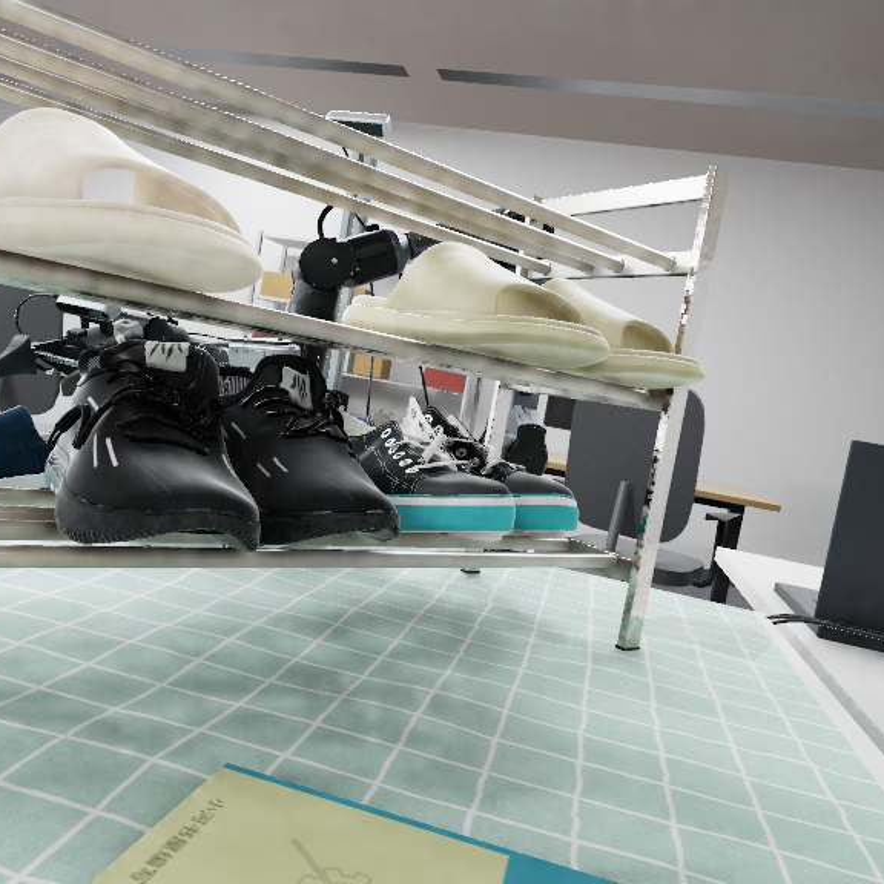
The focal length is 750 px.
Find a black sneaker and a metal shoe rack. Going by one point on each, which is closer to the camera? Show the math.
Black sneaker: at (132, 491), depth ≈ 38.0 cm
Metal shoe rack: at (398, 192), depth ≈ 53.4 cm
Compare the depths: 38.0 < 53.4
Closer to the camera: black sneaker
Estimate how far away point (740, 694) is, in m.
0.57
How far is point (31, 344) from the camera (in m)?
1.02
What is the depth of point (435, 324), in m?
0.47
